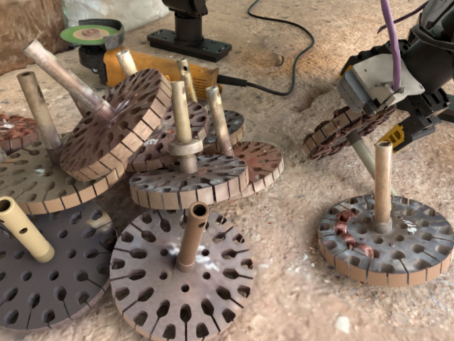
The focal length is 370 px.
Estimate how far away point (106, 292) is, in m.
0.367
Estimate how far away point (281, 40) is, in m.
0.985
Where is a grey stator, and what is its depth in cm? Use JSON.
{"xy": [371, 236], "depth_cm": 40.0}
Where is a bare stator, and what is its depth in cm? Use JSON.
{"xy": [185, 251], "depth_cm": 32.3}
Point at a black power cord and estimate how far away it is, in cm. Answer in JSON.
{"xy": [234, 83], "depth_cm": 66.7}
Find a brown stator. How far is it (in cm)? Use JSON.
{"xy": [122, 107], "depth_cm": 37.5}
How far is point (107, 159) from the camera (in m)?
0.329
